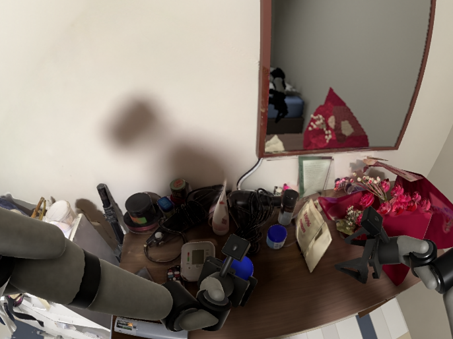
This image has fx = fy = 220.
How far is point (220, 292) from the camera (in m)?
0.309
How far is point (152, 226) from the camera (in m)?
0.669
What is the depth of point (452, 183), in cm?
69.1
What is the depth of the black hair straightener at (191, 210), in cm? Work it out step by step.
Actual size ≈ 21.6 cm
Edges: (172, 230), (218, 184)
Size in the image = √((218 - 172)² + (230 - 184)²) = 65 px
Distance = focal length × actual size / size in the image = 220 × 21.6 / 65 = 73.1 cm
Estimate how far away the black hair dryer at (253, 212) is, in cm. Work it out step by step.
Actual size ≈ 12.3 cm
Edges: (230, 213), (267, 212)
Size in the image = √((267 - 230)² + (213 - 212)²) = 37 px
Distance = focal length × actual size / size in the image = 220 × 12.3 / 37 = 73.1 cm
